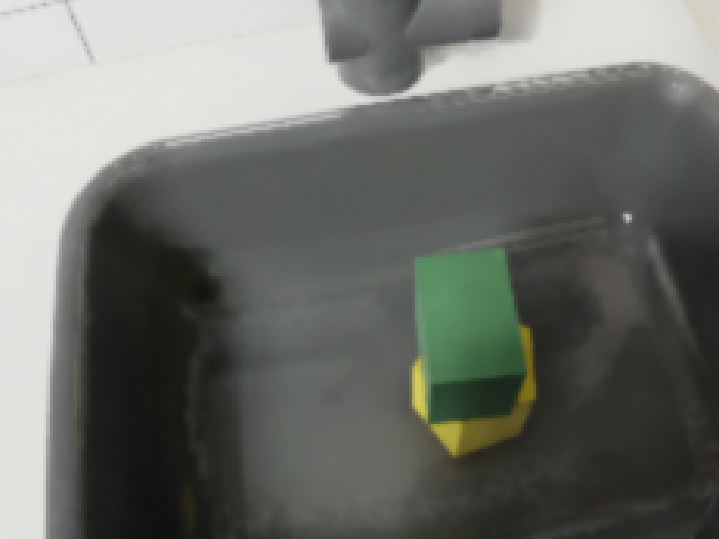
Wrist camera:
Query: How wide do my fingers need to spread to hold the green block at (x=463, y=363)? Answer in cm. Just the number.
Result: 2.8
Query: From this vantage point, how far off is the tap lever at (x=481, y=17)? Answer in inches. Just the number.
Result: 9.7
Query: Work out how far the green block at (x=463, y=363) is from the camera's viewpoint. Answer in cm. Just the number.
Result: 19.1
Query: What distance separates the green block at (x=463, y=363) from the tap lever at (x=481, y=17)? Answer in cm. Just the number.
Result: 11.8
